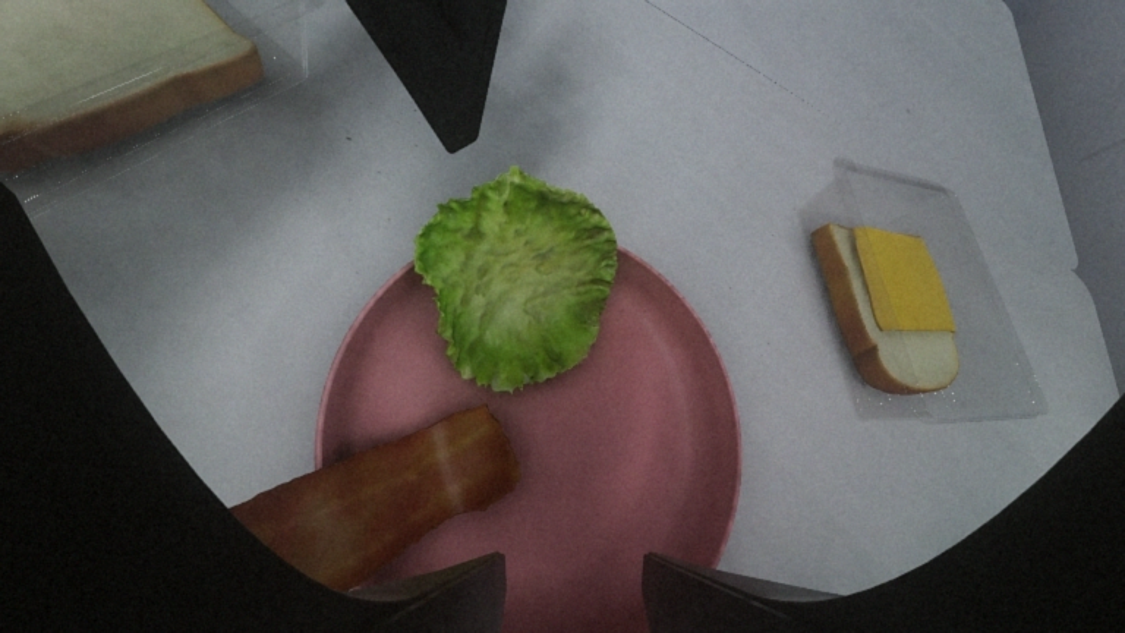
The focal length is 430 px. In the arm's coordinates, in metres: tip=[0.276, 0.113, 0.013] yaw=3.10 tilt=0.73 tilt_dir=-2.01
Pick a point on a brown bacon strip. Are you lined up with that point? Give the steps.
Brown bacon strip: pixel (340, 545)
Spot straight below the gripper: (492, 523)
Offset right in the image ~ -0.062 m
Offset up in the image ~ -0.002 m
Image right, in the arm's axes = (cos(yaw), sin(yaw)) = (cos(3.10), sin(3.10)) = (-0.999, 0.042)
Image up, in the arm's axes = (-sin(yaw), cos(yaw)) = (-0.042, -0.999)
Move = offset right * image right + offset up * image up = -0.062 * (-0.999, 0.042) + (-0.002) * (-0.042, -0.999) = (0.062, -0.001) m
Target = tip + move = (0.276, 0.113) + (0.062, -0.001) = (0.338, 0.112) m
Length of the move = sqrt(0.062**2 + (-0.001)**2) = 0.062 m
Lined up (within 0.02 m)? 0.062 >= 0.02, so no
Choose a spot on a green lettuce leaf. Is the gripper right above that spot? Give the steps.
Green lettuce leaf: pixel (507, 327)
Spot straight below the gripper: (492, 523)
Offset right in the image ~ 0.001 m
Offset up in the image ~ 0.097 m
Image right, in the arm's axes = (cos(yaw), sin(yaw)) = (cos(3.10), sin(3.10)) = (-0.999, 0.042)
Image up, in the arm's axes = (-sin(yaw), cos(yaw)) = (-0.042, -0.999)
Move = offset right * image right + offset up * image up = 0.001 * (-0.999, 0.042) + 0.097 * (-0.042, -0.999) = (-0.005, -0.097) m
Target = tip + move = (0.276, 0.113) + (-0.005, -0.097) = (0.271, 0.016) m
Length of the move = sqrt((-0.005)**2 + (-0.097)**2) = 0.097 m
Lined up (within 0.02 m)? 0.097 >= 0.02, so no
